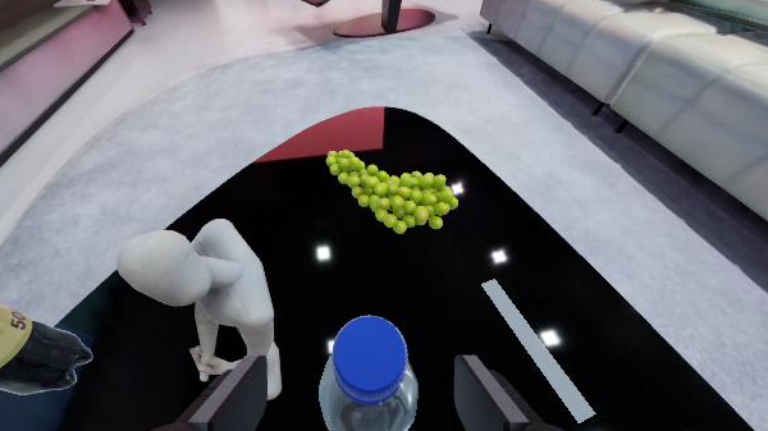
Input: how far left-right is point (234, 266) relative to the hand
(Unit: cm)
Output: left 10 cm
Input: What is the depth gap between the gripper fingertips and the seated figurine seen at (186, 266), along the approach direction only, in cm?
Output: 7 cm
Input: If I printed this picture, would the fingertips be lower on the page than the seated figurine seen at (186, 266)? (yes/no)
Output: yes
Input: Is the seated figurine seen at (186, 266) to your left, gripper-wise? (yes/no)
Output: yes
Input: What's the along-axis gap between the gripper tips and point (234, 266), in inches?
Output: 4 in
